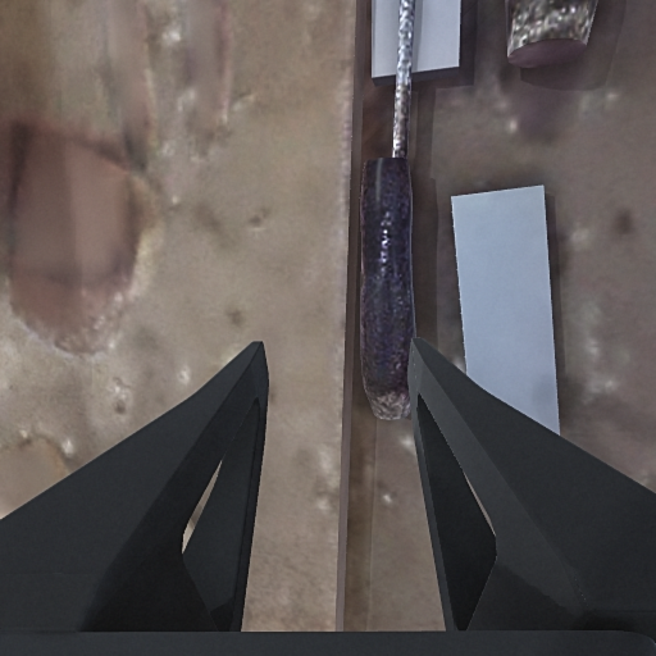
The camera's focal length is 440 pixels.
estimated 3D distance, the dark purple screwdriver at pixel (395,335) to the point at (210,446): 121mm.
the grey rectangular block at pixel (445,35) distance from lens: 171mm.
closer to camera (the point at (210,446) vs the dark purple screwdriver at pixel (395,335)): The point at (210,446).
